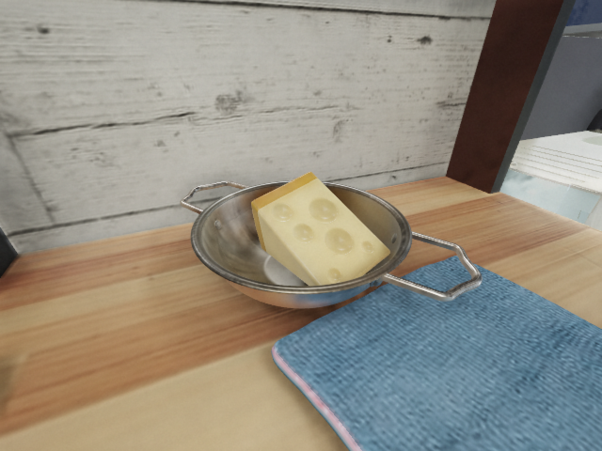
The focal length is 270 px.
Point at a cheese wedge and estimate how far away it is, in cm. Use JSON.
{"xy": [286, 229], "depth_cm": 11.9}
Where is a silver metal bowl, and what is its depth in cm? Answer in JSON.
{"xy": [221, 239], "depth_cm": 13.6}
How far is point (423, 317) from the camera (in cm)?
10.5
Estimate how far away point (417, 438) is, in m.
0.07
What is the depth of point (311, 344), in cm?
9.4
